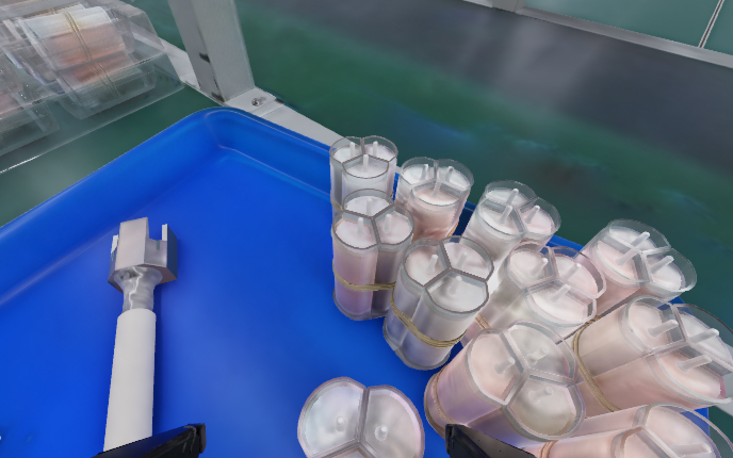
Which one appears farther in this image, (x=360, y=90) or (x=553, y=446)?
(x=360, y=90)

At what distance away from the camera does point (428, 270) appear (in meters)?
0.121

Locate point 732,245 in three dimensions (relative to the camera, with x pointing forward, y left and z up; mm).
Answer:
(224, -248, -12)

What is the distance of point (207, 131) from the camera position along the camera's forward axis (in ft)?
0.805

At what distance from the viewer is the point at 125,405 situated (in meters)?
0.124

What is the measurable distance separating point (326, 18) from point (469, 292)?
482 mm

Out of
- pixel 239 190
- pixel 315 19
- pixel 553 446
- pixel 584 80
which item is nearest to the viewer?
pixel 553 446

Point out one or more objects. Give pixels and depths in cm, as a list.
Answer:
- white metal post (194,13): 24.6 cm

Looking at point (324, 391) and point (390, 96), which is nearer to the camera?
point (324, 391)

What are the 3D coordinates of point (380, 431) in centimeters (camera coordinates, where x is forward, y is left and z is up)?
(8.0, -0.4, -5.2)

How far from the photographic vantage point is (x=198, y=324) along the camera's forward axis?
0.163 metres

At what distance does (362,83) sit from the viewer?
345 millimetres

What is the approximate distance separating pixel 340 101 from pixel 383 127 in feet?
0.195

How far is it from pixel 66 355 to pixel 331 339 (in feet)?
0.435

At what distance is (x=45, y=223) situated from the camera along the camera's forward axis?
175 mm

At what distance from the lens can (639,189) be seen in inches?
10.09

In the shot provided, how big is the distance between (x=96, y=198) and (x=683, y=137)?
47.8 centimetres

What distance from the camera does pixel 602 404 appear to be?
4.77 inches
